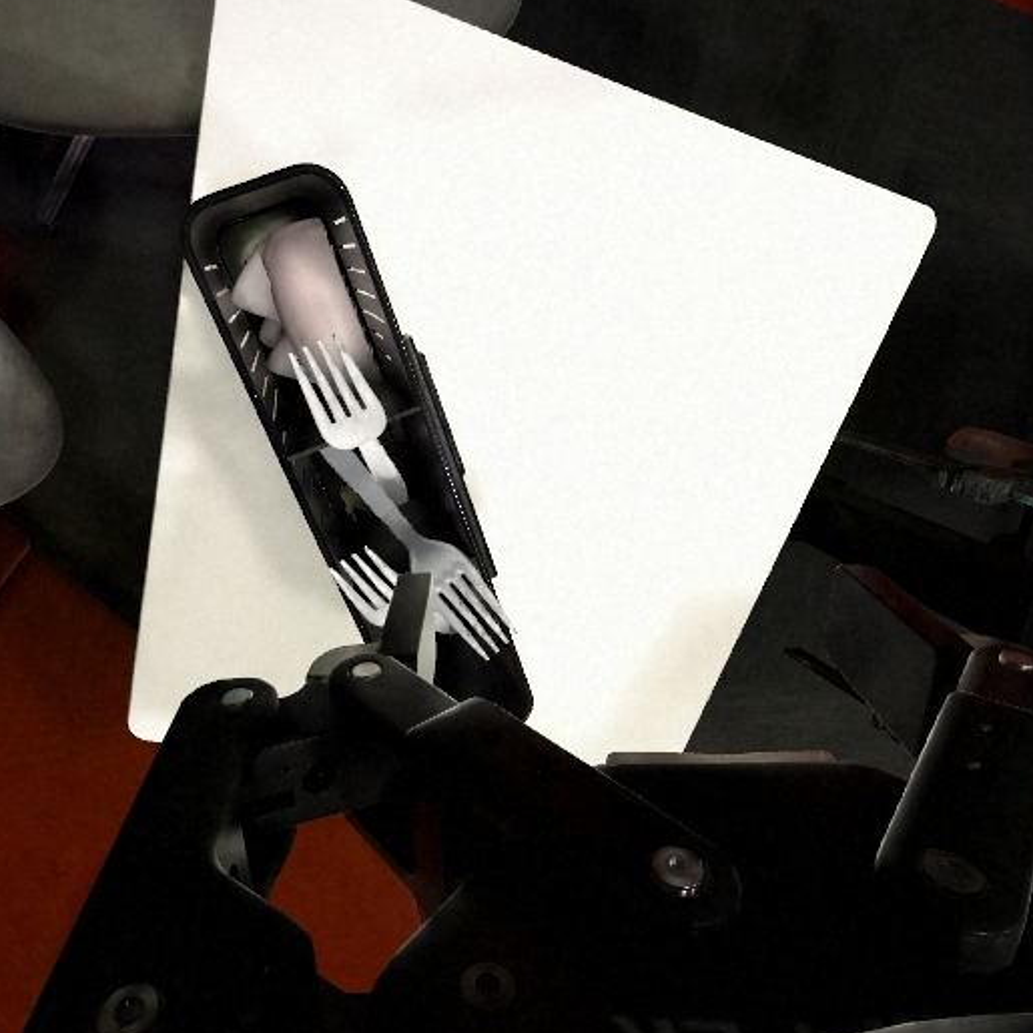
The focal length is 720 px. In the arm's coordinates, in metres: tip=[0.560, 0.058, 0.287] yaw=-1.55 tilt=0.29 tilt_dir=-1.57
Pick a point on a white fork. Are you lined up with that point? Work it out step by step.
White fork: pixel (362, 432)
Going straight down, the gripper lands at: (410, 397)
Error right in the image ≈ -0.041 m
Error up in the image ≈ 0.009 m, ignoring height (the point only appears below the landing spot because of the viewpoint)
Image right, in the arm's axes = (cos(yaw), sin(yaw)) = (cos(-1.55), sin(-1.55)) = (0.021, -1.000)
Image up, in the arm's axes = (-sin(yaw), cos(yaw)) = (1.000, 0.021)
Move = error right × image right + error up × image up = -0.041 × (0.021, -1.000) + 0.009 × (1.000, 0.021) = (0.008, 0.041) m
Goal = tip + move = (0.560, 0.058) + (0.008, 0.041) = (0.568, 0.099) m
Distance to move = √(0.008² + 0.041²) = 0.042 m
Lined up (within 0.02 m)? 0.042 ≥ 0.02, so no
